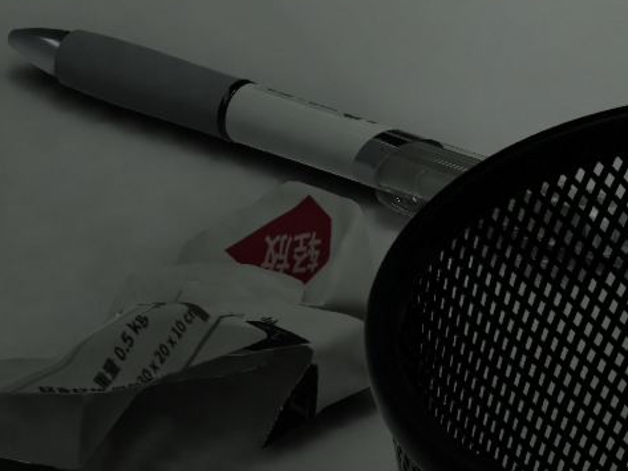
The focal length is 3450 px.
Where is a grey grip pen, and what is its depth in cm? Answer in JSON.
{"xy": [397, 173], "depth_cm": 59.9}
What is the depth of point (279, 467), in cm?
54.7
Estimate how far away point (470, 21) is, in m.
0.66
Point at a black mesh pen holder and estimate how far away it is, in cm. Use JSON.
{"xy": [398, 360], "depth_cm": 40.1}
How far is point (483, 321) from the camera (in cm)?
44.0
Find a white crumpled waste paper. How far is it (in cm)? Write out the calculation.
Pixel: (211, 332)
Opposite edges: (26, 462), (371, 257)
Span in pixels = √((371 − 26)² + (462 − 257)²) = 401 px
Actual span ≈ 6.5 cm
Depth = focal length × actual span / span in pixels = 3450 × 6.5 / 401 = 55.9 cm
